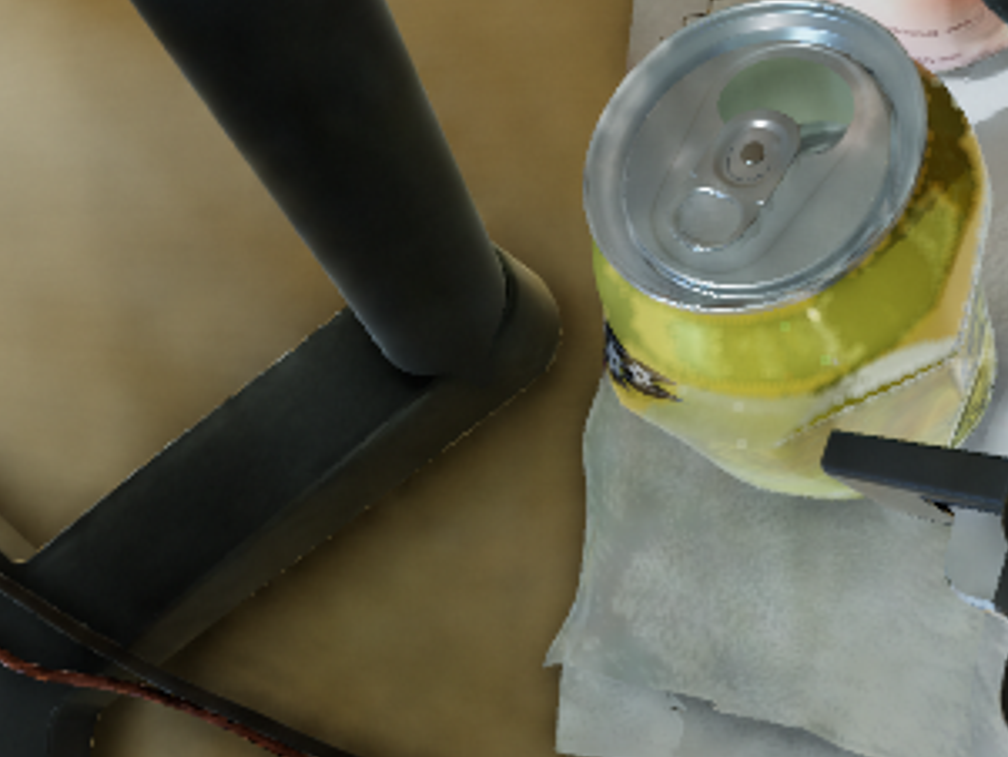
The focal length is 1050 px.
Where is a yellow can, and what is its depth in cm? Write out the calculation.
Pixel: (725, 199)
Edges: (592, 252), (983, 244)
Apparent size = √((983 - 592)² + (252 - 244)²) = 391 px
Real size ≈ 5.9 cm
Distance = focal length × real size / apparent size = 1050 × 5.9 / 391 = 15.8 cm
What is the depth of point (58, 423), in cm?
35.8
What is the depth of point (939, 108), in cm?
15.7
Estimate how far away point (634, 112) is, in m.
0.174
